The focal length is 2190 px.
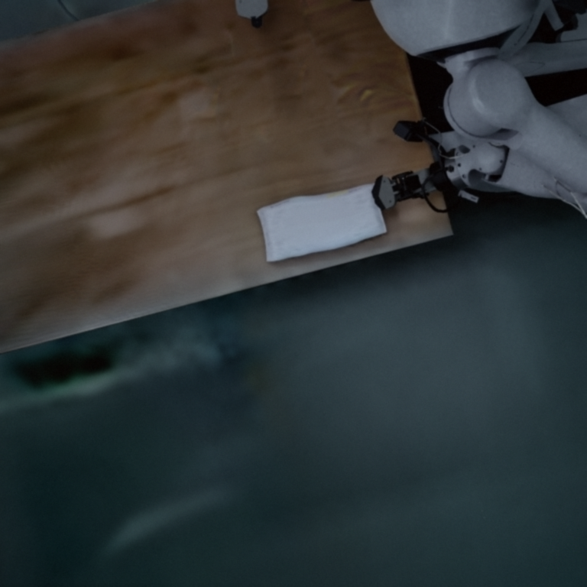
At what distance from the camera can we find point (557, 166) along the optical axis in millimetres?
3748

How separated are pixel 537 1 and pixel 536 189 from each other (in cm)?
36.4

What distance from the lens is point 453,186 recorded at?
4.106m

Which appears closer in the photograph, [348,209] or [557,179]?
[557,179]

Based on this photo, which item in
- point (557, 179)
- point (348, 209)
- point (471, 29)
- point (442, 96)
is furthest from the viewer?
point (442, 96)

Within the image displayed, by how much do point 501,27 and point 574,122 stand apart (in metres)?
0.990

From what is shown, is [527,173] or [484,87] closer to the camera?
[484,87]

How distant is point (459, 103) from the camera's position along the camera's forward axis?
3718mm

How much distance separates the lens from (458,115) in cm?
373.5

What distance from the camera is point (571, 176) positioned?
3.757 meters

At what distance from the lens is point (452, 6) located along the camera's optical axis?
364.8 centimetres

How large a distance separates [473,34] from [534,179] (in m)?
0.379

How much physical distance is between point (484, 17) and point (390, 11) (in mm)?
174

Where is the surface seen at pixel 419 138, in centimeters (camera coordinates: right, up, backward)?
(23.8, 29.3, -414.2)

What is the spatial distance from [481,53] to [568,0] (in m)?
0.175

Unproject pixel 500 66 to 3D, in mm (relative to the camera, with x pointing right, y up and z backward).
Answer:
(350, 383, -3702)

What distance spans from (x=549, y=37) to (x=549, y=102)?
5.36 inches

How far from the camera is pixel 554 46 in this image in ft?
13.978

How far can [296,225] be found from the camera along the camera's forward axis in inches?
168.33

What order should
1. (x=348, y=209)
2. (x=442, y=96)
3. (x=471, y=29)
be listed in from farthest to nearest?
(x=442, y=96)
(x=348, y=209)
(x=471, y=29)

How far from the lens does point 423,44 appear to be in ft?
12.201

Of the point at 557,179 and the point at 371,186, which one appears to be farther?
the point at 371,186

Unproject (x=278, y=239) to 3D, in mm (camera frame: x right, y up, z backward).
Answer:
(-29, 105, -4279)
